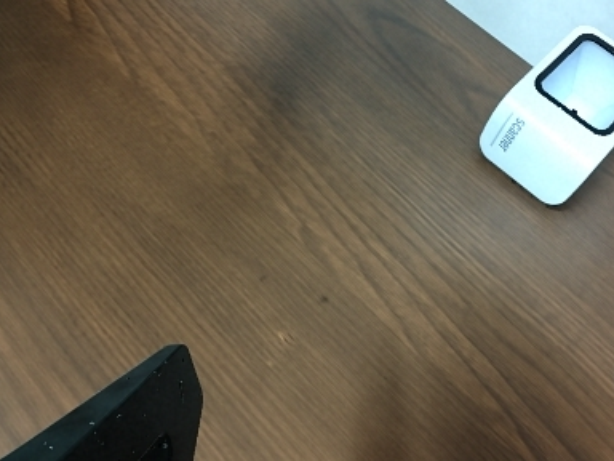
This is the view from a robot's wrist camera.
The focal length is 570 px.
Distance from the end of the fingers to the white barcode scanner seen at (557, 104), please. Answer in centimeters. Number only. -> 38.7
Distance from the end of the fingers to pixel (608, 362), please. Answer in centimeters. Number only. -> 33.2
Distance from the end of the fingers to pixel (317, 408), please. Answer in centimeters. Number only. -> 22.4
